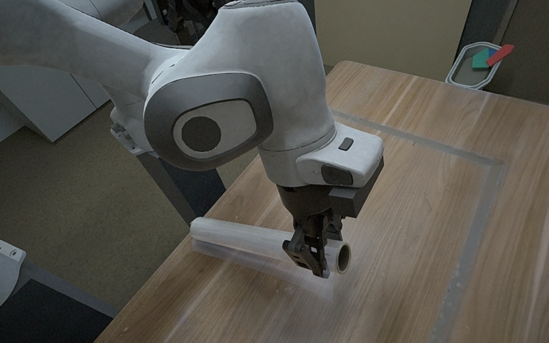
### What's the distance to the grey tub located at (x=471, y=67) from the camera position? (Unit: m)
Its depth is about 1.60 m.

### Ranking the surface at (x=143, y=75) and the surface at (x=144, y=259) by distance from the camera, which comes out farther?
The surface at (x=144, y=259) is deeper.

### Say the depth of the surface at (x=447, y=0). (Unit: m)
I'd say 1.67 m.

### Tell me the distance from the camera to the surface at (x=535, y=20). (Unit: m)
It's 1.60 m away.

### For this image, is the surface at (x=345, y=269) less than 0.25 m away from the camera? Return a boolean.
False

